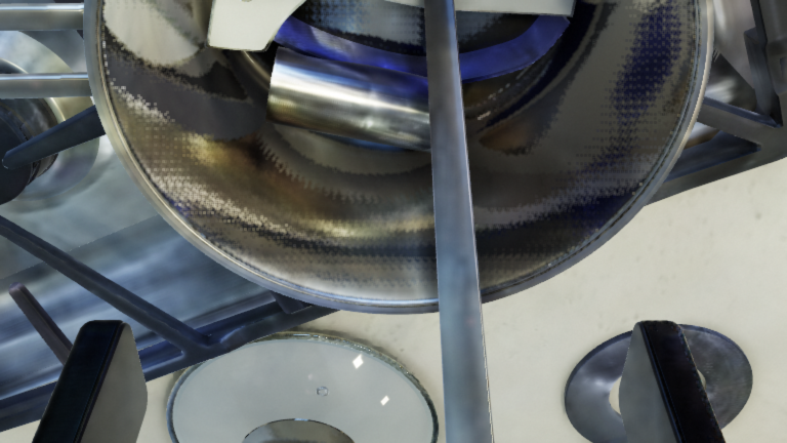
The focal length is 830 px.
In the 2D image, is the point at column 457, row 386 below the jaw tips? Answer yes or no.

Yes.

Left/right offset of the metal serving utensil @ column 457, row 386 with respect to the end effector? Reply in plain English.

For the metal serving utensil @ column 457, row 386: 0.023 m right.

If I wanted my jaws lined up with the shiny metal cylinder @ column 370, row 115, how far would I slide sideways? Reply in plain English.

Roughly 0.006 m left for the shiny metal cylinder @ column 370, row 115.

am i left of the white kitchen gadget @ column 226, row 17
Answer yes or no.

No

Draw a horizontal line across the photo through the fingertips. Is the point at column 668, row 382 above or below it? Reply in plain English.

In the photo, the point at column 668, row 382 is below the fingertips.

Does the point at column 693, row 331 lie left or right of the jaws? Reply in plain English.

Right, judging by the image.

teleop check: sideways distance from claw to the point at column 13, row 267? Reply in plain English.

Close to 0.227 m left.

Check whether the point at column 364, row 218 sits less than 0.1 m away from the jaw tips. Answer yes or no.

No

